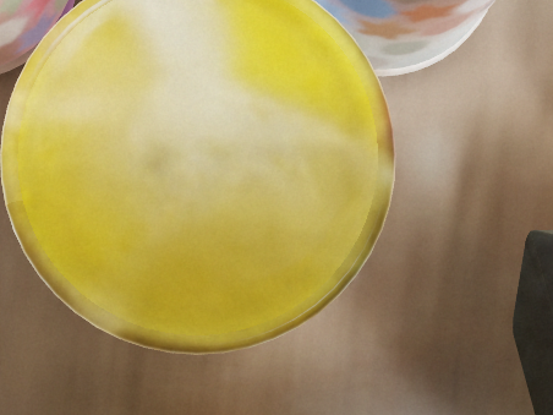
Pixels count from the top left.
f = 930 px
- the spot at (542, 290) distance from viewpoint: 11 centimeters
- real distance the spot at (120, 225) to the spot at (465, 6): 10 centimeters
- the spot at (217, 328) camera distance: 14 centimeters
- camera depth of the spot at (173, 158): 14 centimeters
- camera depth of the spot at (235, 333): 14 centimeters
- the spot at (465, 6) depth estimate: 20 centimeters
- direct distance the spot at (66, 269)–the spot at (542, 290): 7 centimeters
